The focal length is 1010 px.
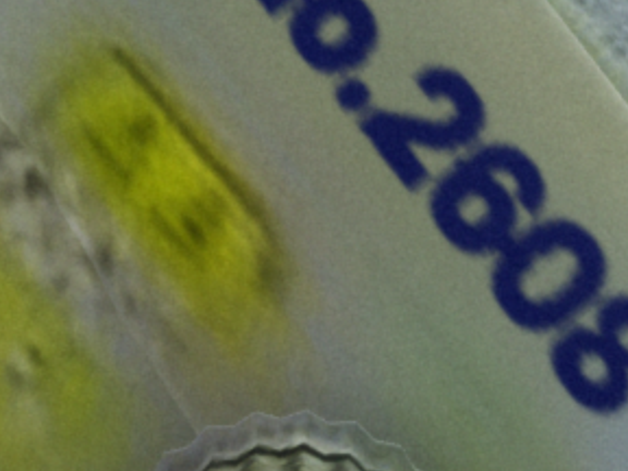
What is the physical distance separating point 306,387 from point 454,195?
34 mm

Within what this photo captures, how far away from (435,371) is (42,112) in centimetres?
6.6

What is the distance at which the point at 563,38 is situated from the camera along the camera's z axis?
15.2 cm

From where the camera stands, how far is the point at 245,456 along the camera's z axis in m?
0.13

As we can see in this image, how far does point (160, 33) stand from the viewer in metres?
0.14

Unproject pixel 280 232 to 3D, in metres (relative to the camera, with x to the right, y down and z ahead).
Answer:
(-0.005, 0.000, 0.140)

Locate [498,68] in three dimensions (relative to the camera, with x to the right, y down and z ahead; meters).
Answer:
(0.026, -0.024, 0.143)

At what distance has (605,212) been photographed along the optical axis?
0.464 ft

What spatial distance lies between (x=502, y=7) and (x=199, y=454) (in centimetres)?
7.6

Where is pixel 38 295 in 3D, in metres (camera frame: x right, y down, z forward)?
(-0.039, 0.008, 0.140)

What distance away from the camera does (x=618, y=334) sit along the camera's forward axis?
0.14 m

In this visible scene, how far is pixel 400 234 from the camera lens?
0.459 ft

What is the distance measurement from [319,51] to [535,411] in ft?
0.19

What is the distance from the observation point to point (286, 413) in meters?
0.14

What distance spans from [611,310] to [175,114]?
67 millimetres

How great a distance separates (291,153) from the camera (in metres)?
0.14

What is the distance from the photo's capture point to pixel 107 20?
0.14 m
